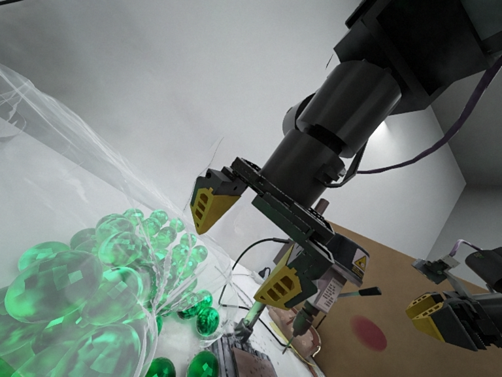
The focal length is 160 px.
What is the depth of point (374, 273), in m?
0.60
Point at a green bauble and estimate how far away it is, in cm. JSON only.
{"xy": [208, 326], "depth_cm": 33.5}
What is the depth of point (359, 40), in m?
0.12
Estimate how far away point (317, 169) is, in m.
0.12
